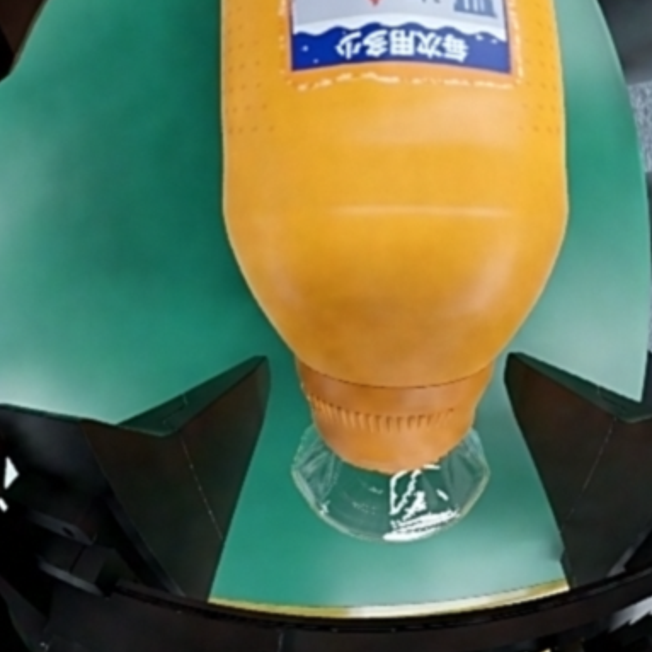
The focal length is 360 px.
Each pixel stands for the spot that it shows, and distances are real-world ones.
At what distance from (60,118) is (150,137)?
67 mm

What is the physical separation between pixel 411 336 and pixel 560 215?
0.039 metres

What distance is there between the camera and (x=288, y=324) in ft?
0.234

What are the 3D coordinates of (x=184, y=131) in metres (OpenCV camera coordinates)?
(-0.057, -0.077, 0.123)

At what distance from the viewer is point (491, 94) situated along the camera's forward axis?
52 millimetres

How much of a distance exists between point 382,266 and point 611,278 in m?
0.116

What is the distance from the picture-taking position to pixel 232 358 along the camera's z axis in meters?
0.152

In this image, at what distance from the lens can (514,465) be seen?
0.147m

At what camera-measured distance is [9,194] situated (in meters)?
0.147

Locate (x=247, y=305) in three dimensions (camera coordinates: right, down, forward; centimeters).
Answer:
(-3.1, -0.8, 14.2)

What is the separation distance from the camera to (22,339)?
0.180m

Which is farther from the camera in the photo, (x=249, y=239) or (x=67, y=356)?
(x=67, y=356)

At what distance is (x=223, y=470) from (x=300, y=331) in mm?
39

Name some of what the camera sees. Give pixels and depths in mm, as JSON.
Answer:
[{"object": "orange bottle", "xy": [446, 50], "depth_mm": 50}]

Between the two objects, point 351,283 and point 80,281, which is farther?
point 80,281

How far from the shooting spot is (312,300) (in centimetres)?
6.4

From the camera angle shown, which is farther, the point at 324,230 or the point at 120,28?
the point at 120,28

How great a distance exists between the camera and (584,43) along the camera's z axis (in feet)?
0.270
